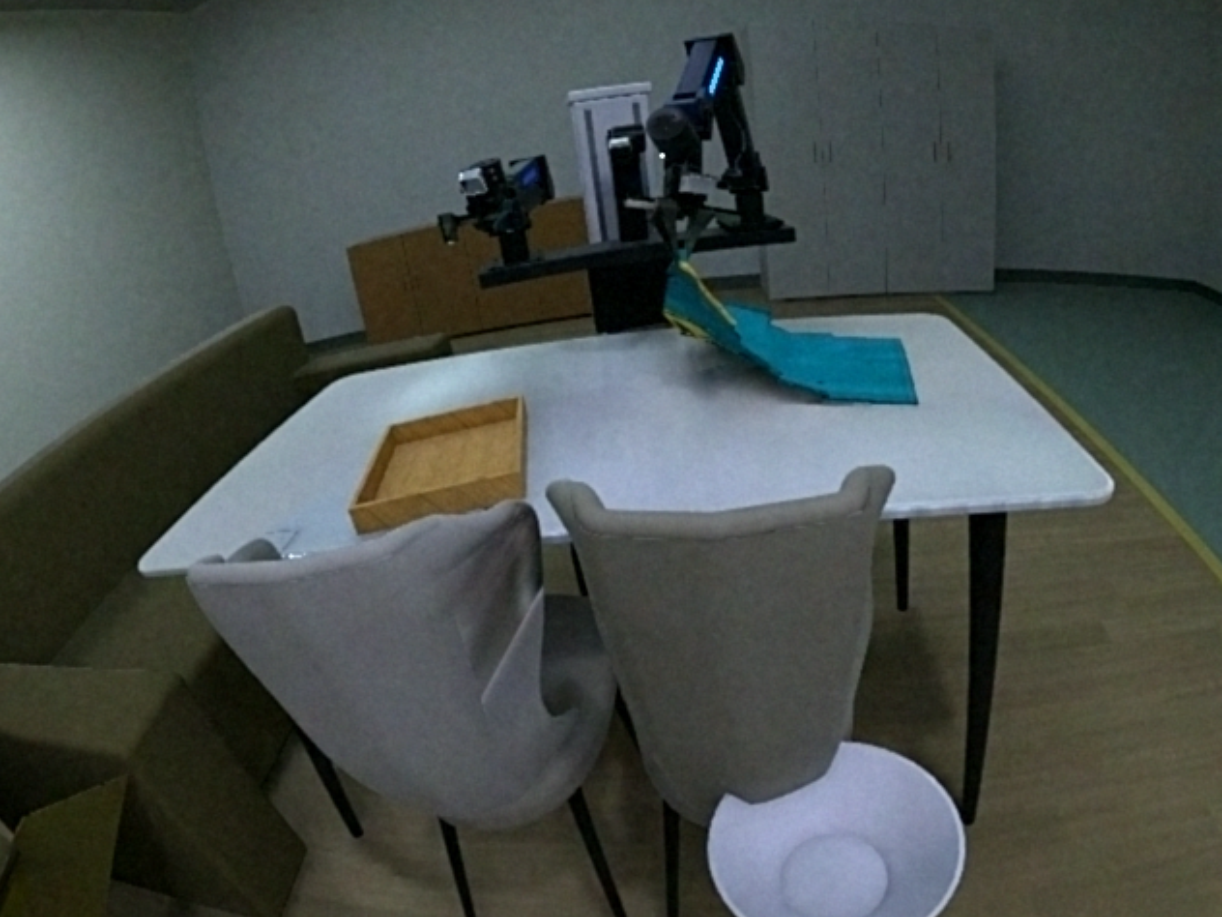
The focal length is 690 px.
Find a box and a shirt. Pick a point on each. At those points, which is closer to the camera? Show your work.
Box: pixel (399, 488), depth ≈ 89.9 cm
Shirt: pixel (863, 376), depth ≈ 107.1 cm
Depths: 89.9 < 107.1
Closer to the camera: box
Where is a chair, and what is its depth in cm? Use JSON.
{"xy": [424, 722], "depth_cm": 61.9}
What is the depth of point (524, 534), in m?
0.66
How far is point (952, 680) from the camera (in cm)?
151.7
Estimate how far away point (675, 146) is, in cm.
85.0
